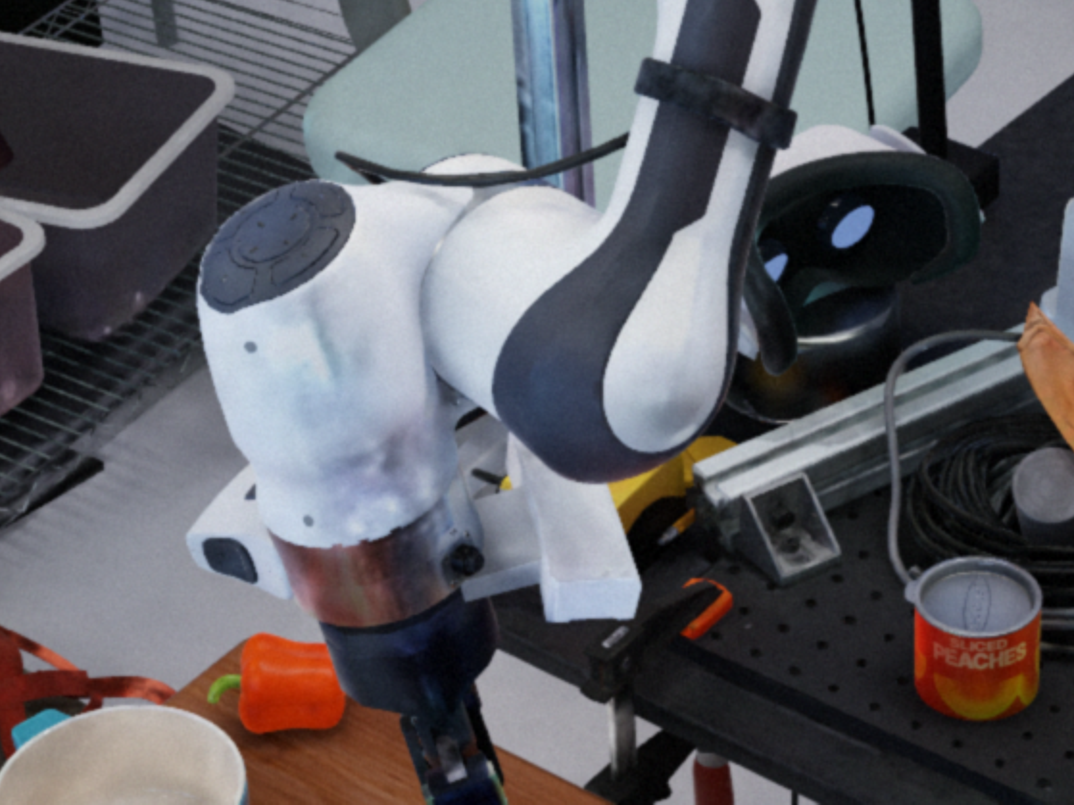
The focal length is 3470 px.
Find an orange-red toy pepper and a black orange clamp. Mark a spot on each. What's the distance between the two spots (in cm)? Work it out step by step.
Orange-red toy pepper: at (298, 669), depth ≈ 179.7 cm
Black orange clamp: at (621, 646), depth ≈ 179.3 cm
Gap across the image ≈ 16.8 cm
Depth gap = 179.7 - 179.3 = 0.4 cm
Straight-line distance = √(gap across the image² + depth gap²) = √(16.8² + 0.4²) = 16.8 cm
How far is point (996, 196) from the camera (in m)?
2.208
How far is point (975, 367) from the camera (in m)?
1.980
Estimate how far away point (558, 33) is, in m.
1.875
